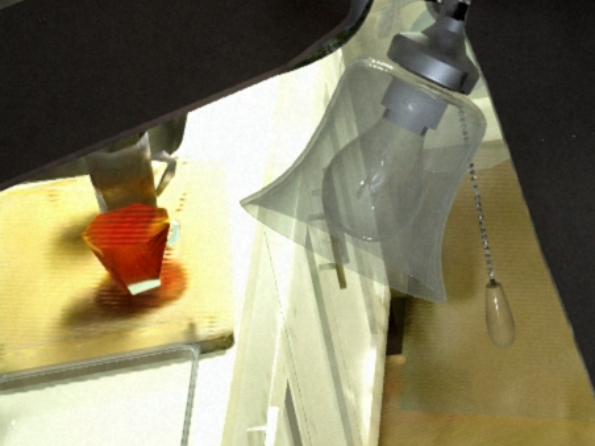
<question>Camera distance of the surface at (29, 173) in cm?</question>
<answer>176</answer>
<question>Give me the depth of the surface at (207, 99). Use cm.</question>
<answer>178</answer>
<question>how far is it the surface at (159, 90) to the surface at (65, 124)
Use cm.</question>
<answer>5</answer>
